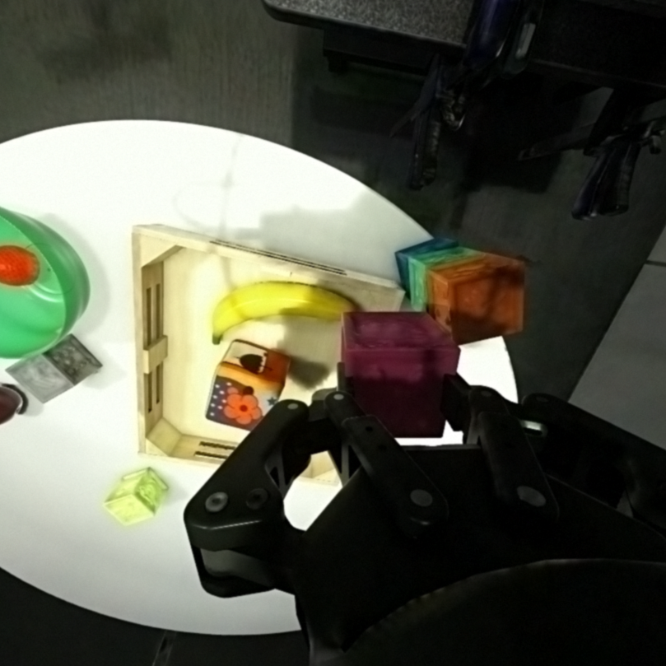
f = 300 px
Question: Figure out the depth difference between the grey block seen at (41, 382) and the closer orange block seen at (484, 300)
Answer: 12.4 centimetres

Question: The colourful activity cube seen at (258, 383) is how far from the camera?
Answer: 32.5 centimetres

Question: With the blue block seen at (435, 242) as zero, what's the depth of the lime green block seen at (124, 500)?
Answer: 6.7 centimetres

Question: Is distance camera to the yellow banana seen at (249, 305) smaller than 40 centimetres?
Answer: yes

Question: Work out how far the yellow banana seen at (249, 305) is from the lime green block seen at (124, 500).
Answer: 36.4 centimetres

